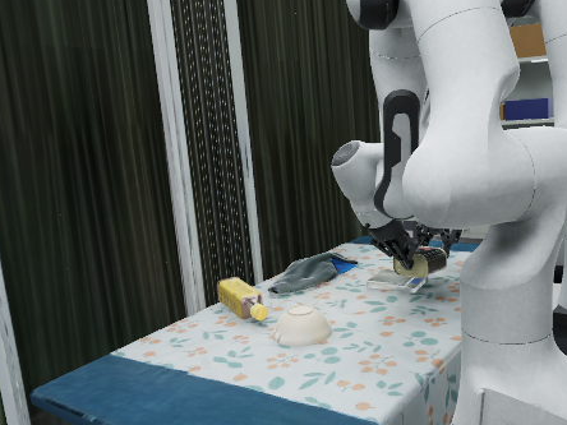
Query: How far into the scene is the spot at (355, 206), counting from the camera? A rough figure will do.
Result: 46 inches
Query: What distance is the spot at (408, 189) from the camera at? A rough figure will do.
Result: 26 inches
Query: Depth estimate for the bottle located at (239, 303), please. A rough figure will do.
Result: 49 inches
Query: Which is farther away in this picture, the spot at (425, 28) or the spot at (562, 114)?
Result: The spot at (562, 114)
